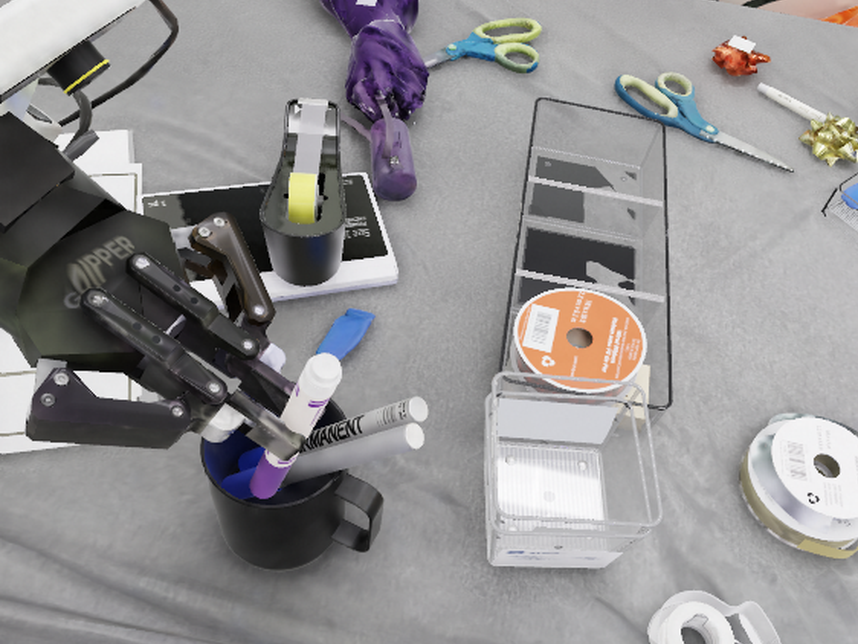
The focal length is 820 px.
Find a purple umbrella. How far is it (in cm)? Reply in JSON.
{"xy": [377, 17], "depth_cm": 84.2}
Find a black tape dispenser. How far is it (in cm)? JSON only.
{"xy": [293, 252], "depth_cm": 60.6}
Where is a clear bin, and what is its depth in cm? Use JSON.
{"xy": [591, 554], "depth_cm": 52.1}
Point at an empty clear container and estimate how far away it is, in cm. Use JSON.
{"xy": [562, 458], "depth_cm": 57.6}
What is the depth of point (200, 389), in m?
0.35
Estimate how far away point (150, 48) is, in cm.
82.7
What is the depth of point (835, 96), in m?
0.95
